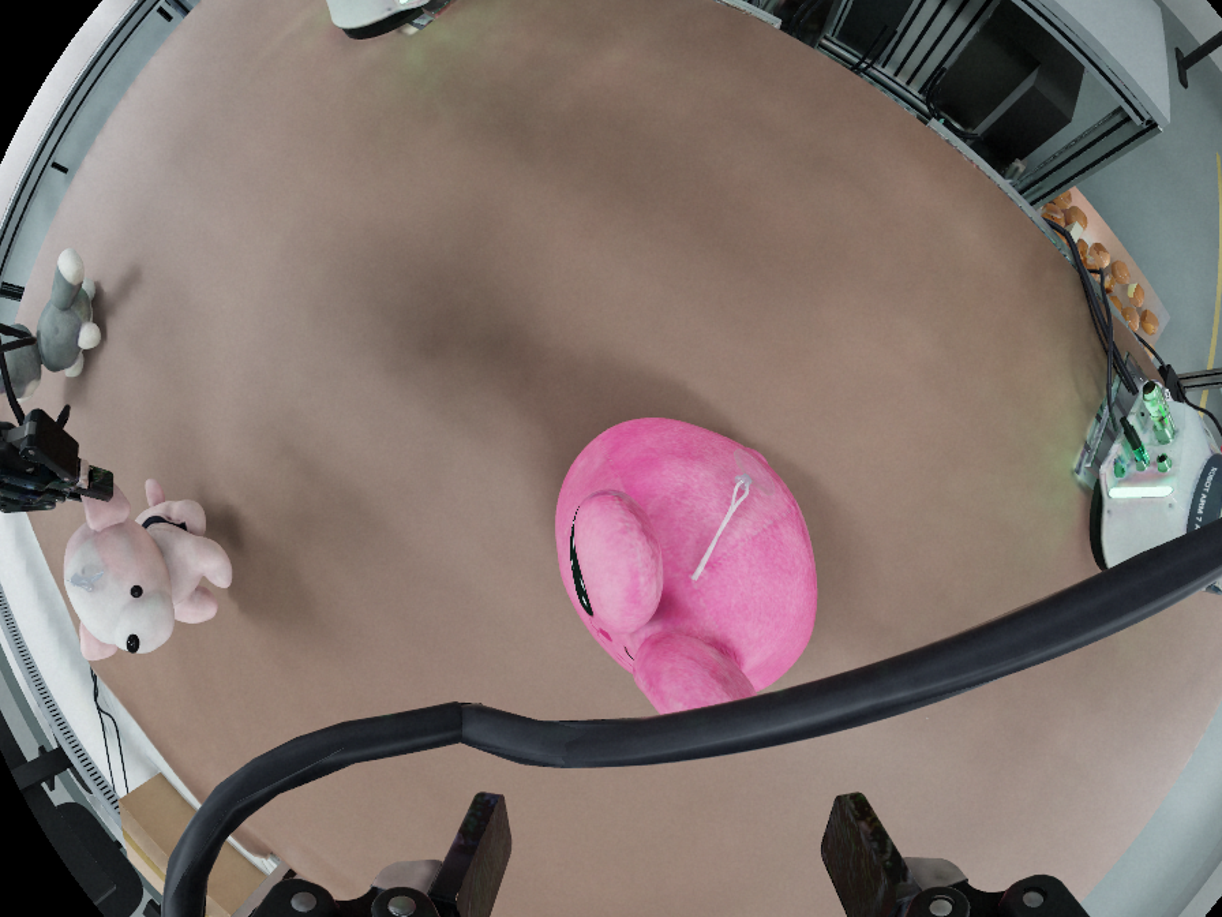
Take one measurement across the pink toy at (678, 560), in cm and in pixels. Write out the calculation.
True size: about 14.0 cm
Opposite edges: (564, 585), (808, 533)
Size in the image = sqrt((808 - 564)^2 + (585 - 533)^2) = 249 px
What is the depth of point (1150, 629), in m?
0.378
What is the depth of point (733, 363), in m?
0.371
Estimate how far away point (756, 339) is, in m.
0.371
